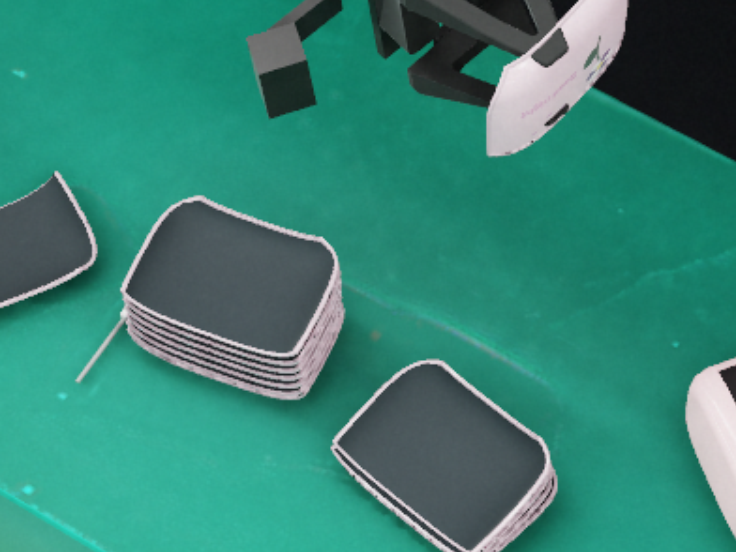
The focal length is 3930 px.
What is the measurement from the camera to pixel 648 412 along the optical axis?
206.3 centimetres

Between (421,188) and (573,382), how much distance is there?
0.151 m

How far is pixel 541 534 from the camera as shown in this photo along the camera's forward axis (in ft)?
6.627

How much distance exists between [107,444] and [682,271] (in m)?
0.324

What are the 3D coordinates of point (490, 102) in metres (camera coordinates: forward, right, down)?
(1.841, 0.057, -0.081)

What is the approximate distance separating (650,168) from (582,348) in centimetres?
12.7

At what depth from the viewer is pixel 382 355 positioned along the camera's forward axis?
6.846ft

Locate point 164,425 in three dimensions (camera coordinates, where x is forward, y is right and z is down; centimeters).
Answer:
(206.2, -10.7, 7.8)

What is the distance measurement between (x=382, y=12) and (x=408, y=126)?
0.934 ft

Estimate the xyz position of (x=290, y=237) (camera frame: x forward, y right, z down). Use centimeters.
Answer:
(205.6, -4.1, -2.0)

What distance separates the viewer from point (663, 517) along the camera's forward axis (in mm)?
2025

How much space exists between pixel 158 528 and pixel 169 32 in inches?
13.00

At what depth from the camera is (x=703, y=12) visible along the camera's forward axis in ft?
10.355

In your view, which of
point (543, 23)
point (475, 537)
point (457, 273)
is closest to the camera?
point (543, 23)

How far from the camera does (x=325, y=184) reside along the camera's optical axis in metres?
2.154

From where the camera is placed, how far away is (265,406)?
2069 mm

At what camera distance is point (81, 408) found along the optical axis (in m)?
2.069

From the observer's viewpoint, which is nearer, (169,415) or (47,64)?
(169,415)

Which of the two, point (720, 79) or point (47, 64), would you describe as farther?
point (720, 79)

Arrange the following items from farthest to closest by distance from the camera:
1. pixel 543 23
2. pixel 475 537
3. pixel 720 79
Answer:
pixel 720 79 > pixel 475 537 > pixel 543 23

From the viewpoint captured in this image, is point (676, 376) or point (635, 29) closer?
point (676, 376)

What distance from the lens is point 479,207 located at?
2143 millimetres

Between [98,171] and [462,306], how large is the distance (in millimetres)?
220
